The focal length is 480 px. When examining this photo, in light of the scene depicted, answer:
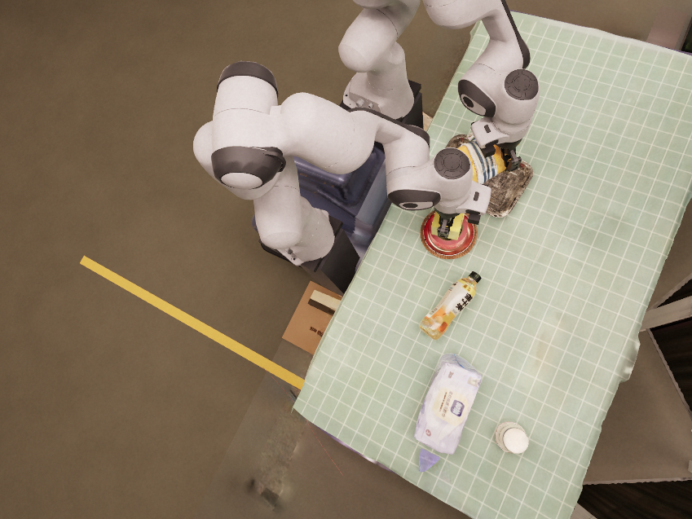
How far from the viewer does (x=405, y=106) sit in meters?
1.47

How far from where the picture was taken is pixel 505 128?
3.698 feet

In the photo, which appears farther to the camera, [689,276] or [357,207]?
[689,276]

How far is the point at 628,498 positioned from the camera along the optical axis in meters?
1.41

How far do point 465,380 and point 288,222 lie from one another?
575 mm

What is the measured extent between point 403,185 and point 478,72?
31.9 cm

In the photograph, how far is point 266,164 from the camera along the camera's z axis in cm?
77.0

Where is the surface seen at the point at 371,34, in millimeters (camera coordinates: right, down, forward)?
(58, -531, 1144)

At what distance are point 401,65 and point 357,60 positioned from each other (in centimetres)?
19.2

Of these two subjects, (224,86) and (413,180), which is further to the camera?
(413,180)

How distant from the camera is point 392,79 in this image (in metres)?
1.33

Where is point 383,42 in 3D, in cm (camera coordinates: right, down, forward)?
(8.9, -52.0, 116.4)

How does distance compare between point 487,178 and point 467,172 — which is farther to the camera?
point 487,178

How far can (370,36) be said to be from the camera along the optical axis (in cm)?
114.4

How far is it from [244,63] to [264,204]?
34.7cm

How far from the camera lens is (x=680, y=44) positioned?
7.103ft

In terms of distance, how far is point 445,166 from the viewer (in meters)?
0.96
